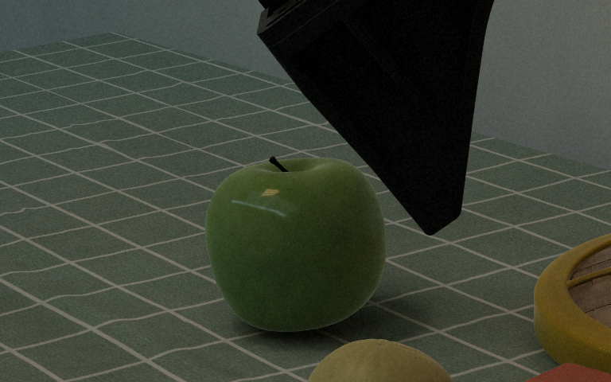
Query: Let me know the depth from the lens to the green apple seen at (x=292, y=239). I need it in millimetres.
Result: 932 mm.
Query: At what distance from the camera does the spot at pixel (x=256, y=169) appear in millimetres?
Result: 960 mm.
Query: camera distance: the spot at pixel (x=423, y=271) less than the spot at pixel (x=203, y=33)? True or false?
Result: True.
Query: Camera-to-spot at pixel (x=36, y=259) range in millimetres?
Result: 1085 mm.
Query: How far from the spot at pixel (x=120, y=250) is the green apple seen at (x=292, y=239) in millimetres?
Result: 183 mm.
